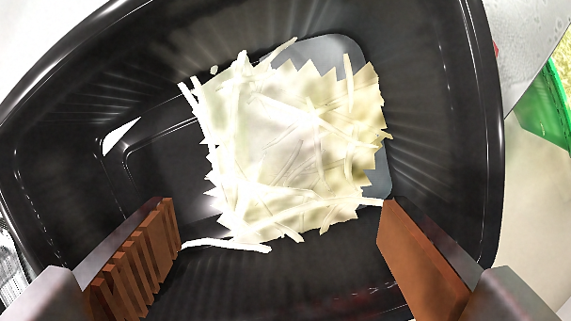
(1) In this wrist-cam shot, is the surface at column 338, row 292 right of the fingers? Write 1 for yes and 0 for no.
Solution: 1
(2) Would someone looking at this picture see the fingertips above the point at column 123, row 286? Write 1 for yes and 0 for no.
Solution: 1.
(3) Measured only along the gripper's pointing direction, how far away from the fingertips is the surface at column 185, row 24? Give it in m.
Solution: Approx. 0.007 metres.
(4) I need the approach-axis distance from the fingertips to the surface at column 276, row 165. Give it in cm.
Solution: Approx. 4.6 centimetres.
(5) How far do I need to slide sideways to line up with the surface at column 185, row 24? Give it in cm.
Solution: Left 2.4 centimetres.
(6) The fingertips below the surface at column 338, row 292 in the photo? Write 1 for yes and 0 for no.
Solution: 0.
